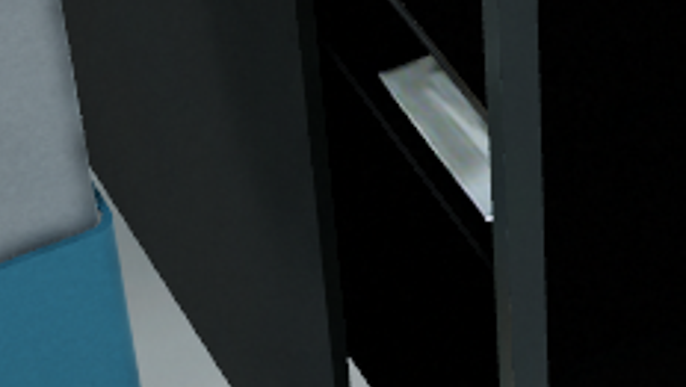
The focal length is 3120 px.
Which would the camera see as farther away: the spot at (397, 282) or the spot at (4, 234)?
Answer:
Out of the spot at (397, 282) and the spot at (4, 234), the one further from the camera is the spot at (397, 282).
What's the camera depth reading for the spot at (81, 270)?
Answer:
The spot at (81, 270) lies at roughly 2.26 m from the camera.
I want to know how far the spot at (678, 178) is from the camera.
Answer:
The spot at (678, 178) sits 2.30 m from the camera.
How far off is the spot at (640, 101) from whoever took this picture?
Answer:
The spot at (640, 101) is at a depth of 2.22 m.
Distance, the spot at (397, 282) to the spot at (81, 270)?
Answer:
The real-world distance between the spot at (397, 282) and the spot at (81, 270) is approximately 0.72 m.
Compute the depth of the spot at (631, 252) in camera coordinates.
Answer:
Measured from the camera, the spot at (631, 252) is 2.33 m away.
